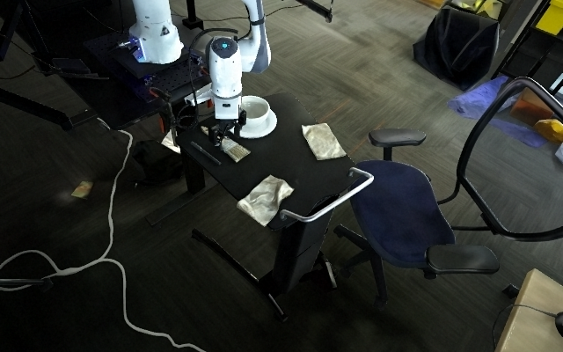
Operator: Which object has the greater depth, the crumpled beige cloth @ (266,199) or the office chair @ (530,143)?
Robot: office chair
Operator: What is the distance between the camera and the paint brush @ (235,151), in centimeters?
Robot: 113.4
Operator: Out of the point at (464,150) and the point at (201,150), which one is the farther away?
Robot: point at (464,150)
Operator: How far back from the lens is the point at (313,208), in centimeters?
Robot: 106.0
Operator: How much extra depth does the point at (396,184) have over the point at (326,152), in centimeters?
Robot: 21.6
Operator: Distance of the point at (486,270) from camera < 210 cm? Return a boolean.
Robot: True
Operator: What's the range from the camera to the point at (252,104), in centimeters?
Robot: 126.3
